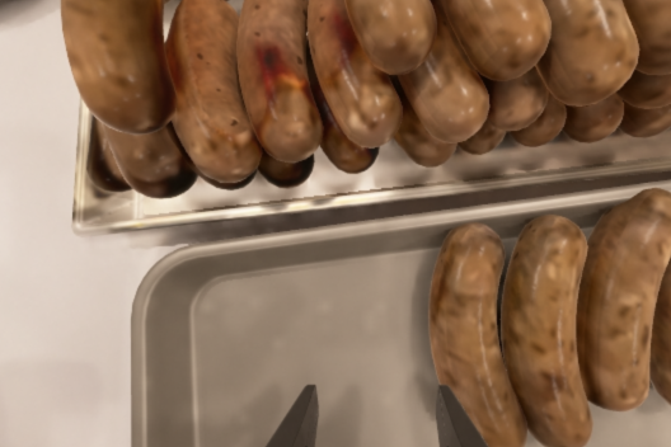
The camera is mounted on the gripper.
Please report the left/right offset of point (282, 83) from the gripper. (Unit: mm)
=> Left by 43 millimetres.
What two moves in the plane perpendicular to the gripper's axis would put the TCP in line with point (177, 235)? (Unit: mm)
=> Left by 122 millimetres, up by 13 millimetres.
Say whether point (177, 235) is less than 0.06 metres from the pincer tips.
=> No.
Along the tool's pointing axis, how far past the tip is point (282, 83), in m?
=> 0.079 metres.
